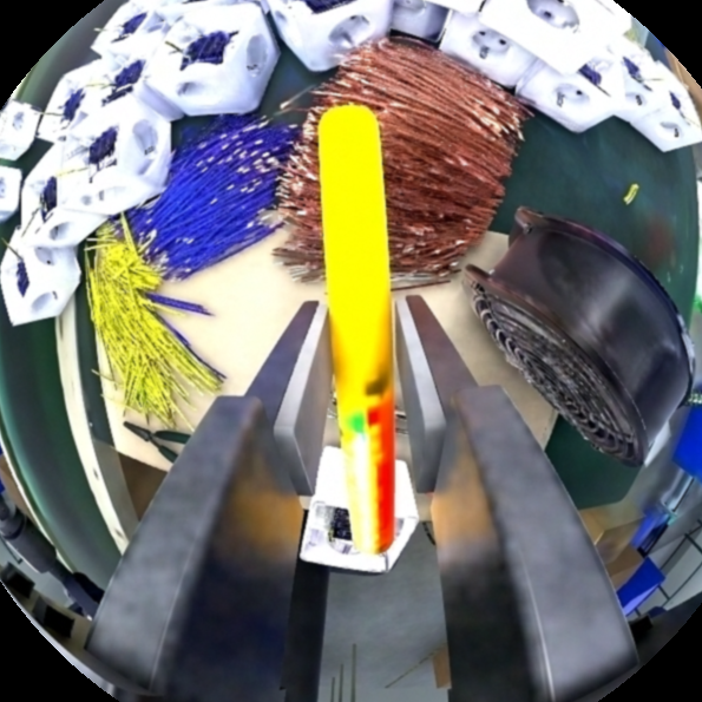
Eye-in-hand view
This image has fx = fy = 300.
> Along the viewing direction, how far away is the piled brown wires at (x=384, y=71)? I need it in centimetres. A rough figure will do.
It's about 15 cm away.
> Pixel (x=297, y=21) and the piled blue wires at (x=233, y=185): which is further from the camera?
That's the piled blue wires at (x=233, y=185).
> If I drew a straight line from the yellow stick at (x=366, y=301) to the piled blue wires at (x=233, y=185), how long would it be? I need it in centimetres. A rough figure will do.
Looks like 19 cm.
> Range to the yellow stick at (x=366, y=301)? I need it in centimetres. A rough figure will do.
Looks like 7 cm.
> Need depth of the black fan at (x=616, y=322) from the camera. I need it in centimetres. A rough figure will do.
Around 8 cm.
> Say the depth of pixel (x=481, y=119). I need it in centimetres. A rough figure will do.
15 cm or so.
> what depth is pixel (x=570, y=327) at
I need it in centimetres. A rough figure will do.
Depth: 9 cm.
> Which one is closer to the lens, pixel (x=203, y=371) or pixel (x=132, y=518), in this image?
Pixel (x=203, y=371) sits closer.
